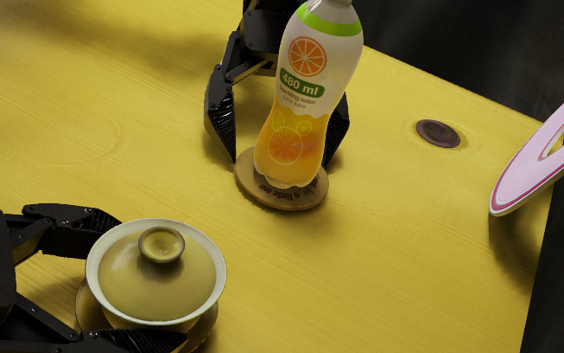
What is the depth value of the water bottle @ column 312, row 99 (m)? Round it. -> 0.49
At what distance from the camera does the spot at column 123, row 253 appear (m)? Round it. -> 0.39
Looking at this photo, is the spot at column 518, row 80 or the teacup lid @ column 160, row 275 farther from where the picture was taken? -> spot at column 518, row 80
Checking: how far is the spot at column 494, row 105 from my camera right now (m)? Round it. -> 0.82
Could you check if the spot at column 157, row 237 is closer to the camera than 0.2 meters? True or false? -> False
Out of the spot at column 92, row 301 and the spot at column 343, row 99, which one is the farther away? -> spot at column 343, row 99
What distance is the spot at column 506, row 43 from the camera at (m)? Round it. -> 0.96
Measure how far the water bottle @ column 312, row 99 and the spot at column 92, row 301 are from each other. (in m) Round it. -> 0.23
